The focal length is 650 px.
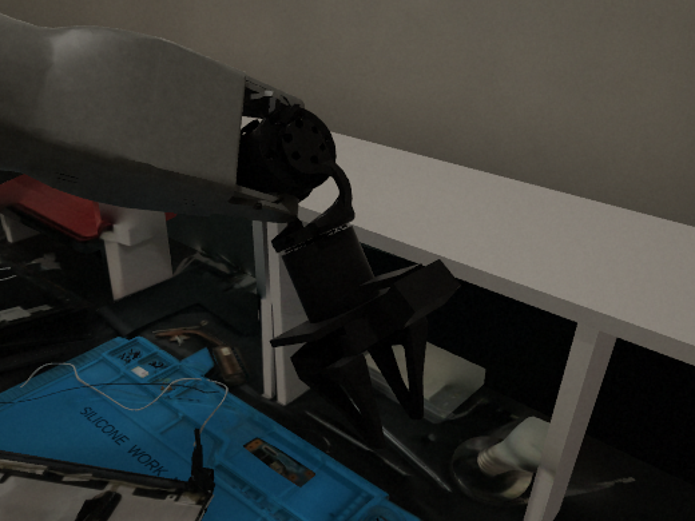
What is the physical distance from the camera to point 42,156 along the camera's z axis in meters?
0.384

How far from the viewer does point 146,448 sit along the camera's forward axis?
2.181 ft

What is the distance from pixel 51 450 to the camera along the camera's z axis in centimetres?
66.2

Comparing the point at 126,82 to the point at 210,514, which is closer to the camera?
the point at 126,82

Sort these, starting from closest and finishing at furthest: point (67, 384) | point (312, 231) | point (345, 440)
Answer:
point (312, 231)
point (345, 440)
point (67, 384)

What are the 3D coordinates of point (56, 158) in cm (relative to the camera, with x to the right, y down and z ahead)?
(-16.8, -6.0, 38.3)

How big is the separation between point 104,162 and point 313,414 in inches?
15.92

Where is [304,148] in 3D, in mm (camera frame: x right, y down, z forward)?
(-30, -77, 445)

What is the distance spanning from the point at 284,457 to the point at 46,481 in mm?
215

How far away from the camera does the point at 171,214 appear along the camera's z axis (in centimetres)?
97.0

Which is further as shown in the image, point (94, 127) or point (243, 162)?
point (243, 162)

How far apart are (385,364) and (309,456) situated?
18.9 centimetres

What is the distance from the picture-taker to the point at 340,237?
1.511 ft

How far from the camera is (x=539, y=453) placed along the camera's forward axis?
0.596m

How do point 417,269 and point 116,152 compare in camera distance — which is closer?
point 116,152

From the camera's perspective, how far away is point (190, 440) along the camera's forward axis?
67.4 cm

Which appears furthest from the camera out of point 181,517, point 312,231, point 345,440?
point 345,440

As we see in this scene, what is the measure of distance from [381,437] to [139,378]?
1.274 ft

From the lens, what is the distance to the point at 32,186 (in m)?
1.032

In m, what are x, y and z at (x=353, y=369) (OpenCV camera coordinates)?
(0.004, 0.072, 0.441)

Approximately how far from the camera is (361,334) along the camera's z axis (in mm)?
452

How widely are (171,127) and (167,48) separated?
0.171 feet

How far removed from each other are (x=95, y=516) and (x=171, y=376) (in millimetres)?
204
